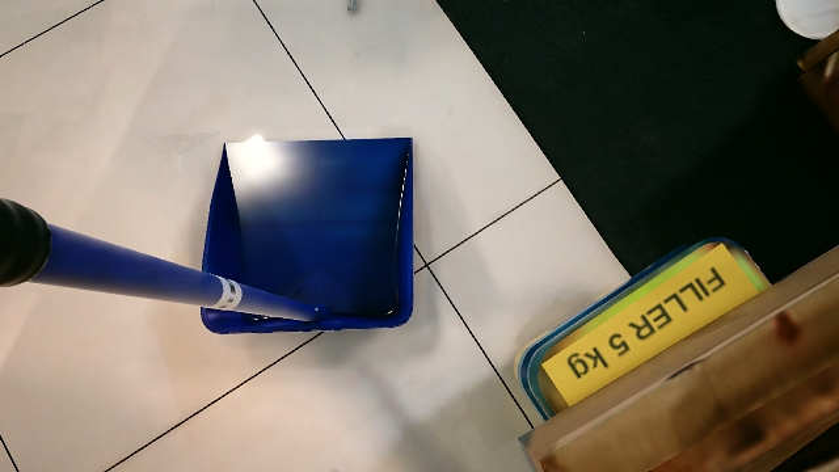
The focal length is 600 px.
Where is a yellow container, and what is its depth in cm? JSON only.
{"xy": [555, 369], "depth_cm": 55.1}
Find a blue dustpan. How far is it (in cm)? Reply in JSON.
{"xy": [351, 220], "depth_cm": 84.4}
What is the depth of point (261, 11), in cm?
89.9
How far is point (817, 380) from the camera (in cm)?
54.7
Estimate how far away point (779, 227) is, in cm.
85.3
